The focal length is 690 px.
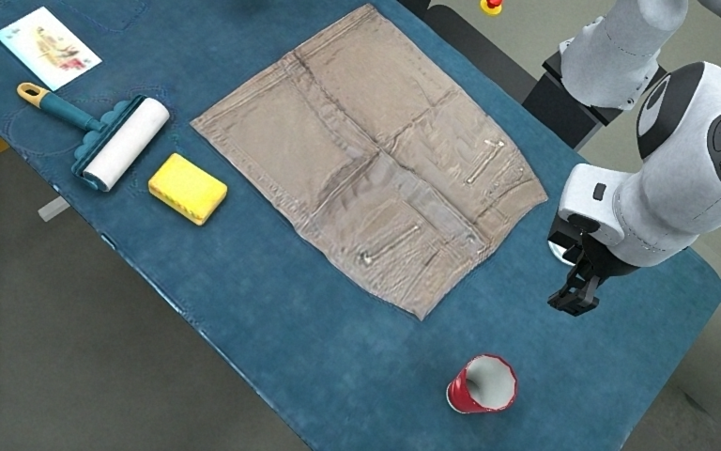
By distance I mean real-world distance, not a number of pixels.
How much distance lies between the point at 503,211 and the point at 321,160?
1.050ft

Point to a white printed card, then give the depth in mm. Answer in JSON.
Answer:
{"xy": [51, 41], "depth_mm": 1138}

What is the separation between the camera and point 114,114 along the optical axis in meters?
1.081

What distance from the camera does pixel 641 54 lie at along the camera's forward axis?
3.906 ft

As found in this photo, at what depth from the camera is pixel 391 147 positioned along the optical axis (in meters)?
1.181

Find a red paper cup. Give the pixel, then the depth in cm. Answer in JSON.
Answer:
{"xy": [483, 382], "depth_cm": 101.8}

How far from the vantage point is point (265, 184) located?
3.623 feet

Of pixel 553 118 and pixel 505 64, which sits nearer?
pixel 553 118

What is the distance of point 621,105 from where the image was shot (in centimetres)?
131.2

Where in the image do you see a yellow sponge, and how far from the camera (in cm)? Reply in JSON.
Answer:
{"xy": [190, 199], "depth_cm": 104.5}

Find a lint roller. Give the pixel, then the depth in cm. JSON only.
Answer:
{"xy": [146, 123], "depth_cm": 106.6}

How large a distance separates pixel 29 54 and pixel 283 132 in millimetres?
428

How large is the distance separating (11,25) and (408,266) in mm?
759

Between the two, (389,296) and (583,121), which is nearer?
(389,296)

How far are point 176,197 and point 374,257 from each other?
317 mm

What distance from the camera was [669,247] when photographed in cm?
67.2

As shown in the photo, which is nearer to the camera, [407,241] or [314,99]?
[407,241]

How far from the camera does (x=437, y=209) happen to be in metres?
1.150

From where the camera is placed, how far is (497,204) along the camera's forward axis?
1.177 metres

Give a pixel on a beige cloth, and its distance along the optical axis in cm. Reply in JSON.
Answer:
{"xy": [396, 165], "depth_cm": 116.3}

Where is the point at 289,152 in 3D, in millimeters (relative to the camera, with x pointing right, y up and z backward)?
(-117, 120, -1140)

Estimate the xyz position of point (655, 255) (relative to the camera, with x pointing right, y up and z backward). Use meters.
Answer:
(0.294, -0.029, -0.689)
